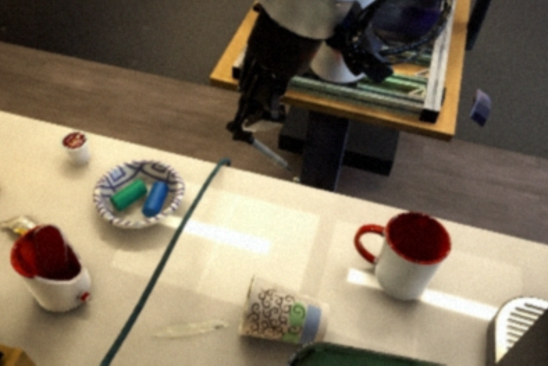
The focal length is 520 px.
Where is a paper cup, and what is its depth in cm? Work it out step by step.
Position in the image: (292, 313)
Edges: (244, 303), (328, 324)
Size in the image = √((328 − 244)² + (324 − 303)²) = 87 px
Physical size ≈ 11.6 cm
Depth = focal length × physical size ÷ size in the image = 520 × 11.6 ÷ 87 = 69.3 cm
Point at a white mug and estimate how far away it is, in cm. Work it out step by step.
Position in the image: (408, 279)
Edges: (375, 271), (443, 226)
Size in the image = √((443 − 375)² + (271 − 226)²) = 82 px
Physical size ≈ 12.3 cm
Depth = focal length × physical size ÷ size in the image = 520 × 12.3 ÷ 82 = 78.0 cm
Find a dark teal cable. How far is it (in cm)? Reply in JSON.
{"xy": [148, 291], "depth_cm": 62.4}
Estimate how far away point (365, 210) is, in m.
0.899
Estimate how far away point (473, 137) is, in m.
2.258
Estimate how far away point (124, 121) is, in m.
2.301
